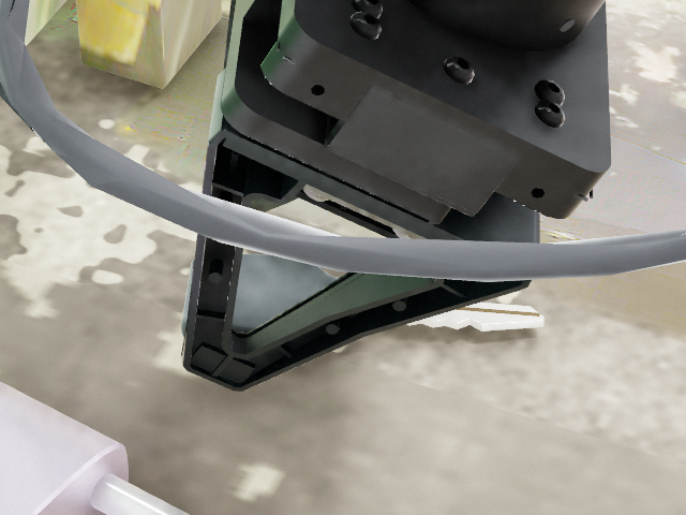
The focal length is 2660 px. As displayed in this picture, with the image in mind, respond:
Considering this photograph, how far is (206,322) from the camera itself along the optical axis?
0.536 metres

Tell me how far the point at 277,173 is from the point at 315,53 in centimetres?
3.9

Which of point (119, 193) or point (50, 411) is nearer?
point (119, 193)

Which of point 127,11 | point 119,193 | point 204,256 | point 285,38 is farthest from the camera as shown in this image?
point 127,11

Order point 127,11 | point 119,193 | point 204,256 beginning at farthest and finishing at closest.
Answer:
1. point 127,11
2. point 204,256
3. point 119,193

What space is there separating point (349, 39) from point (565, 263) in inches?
3.86

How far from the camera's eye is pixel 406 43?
473 millimetres

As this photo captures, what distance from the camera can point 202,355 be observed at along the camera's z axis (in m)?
0.541

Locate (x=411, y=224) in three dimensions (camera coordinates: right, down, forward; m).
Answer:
(0.012, -0.006, 0.487)

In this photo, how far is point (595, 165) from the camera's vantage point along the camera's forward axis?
1.564ft

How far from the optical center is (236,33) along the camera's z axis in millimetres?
489

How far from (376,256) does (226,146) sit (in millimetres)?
96

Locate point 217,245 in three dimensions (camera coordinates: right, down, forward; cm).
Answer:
(-2.5, -0.2, 52.1)

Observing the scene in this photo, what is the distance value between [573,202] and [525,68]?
0.027 m

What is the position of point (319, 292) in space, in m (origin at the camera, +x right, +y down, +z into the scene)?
(-0.005, 0.007, 0.532)

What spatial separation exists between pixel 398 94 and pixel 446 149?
15 mm

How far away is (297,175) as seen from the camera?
481 millimetres

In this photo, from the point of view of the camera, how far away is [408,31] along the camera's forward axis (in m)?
0.476

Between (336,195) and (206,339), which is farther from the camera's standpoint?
(206,339)

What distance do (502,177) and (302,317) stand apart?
0.231 feet

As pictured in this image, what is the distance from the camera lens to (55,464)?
0.512 metres

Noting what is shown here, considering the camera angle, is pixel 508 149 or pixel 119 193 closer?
pixel 119 193

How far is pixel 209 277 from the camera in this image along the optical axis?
0.521 metres
